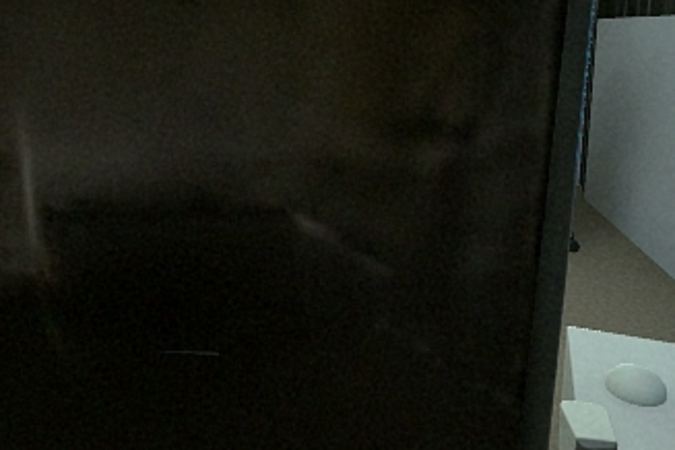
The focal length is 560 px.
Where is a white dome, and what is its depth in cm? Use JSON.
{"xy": [643, 382], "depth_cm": 101.5}
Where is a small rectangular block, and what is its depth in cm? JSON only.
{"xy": [587, 432], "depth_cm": 90.8}
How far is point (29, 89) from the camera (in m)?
0.315
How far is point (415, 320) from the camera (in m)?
0.309
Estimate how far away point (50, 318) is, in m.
0.336
